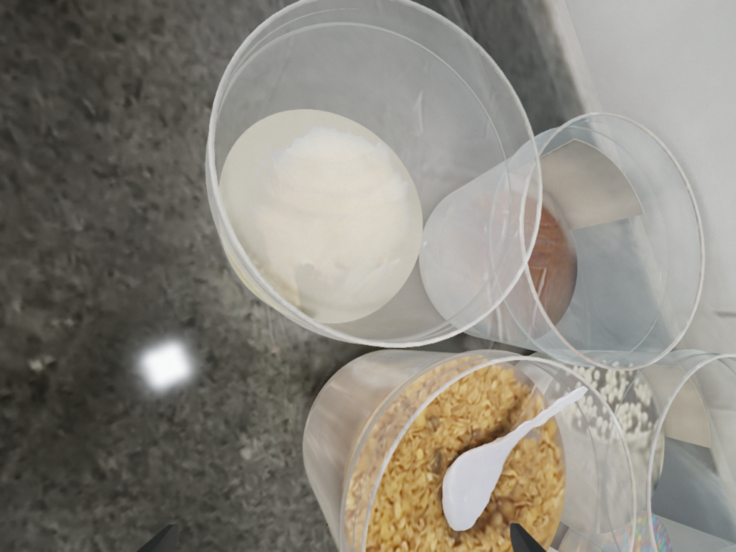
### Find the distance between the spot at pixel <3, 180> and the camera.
282 millimeters.

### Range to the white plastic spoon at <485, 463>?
265 millimeters.

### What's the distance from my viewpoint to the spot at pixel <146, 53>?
320 millimeters.

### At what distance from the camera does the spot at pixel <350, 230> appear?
301 millimeters.

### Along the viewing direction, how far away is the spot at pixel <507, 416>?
275 millimeters.

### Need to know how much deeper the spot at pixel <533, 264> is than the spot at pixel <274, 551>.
58 millimeters.

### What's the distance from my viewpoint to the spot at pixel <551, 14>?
357 millimeters.

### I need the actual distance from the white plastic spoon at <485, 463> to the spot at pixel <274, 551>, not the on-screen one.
190 millimeters.

